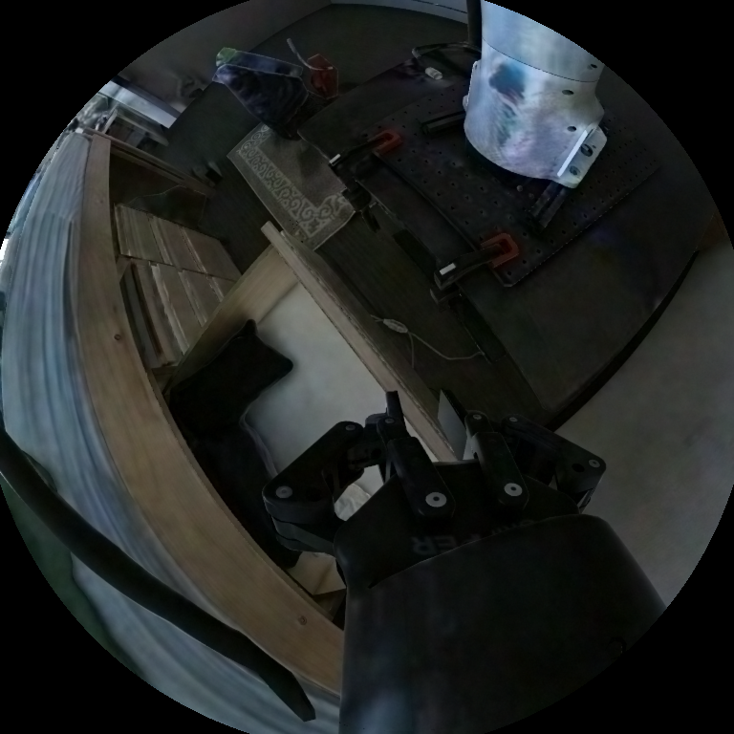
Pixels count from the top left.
Q1. What distance is there between the red container at (326,71) and the dark clothes at (263,368)?
A1. ~156.3 centimeters

Q2. How far is point (332,212) from where the picture was taken?
A2. ~104.0 centimeters

Q3. Can you tell how far the red container at (326,71) is from the camera?
A3. ~74.2 centimeters

Q4. Please tell me whether the dark clothes at (263,368) or the dark tapered container at (260,86) is farther from the camera.
A4. the dark tapered container

Q5. how far point (318,451) from point (464,269)
A5. ~22.5 centimeters

Q6. Estimate how far from the lens point (464,269) is.
A6. ~24.0 centimeters

Q7. Does point (318,451) lie farther from the camera than point (133,495)? Answer yes or no.
A7. no

Q8. Give me the range from the camera to point (213,289).
A8. ~82.0 centimeters

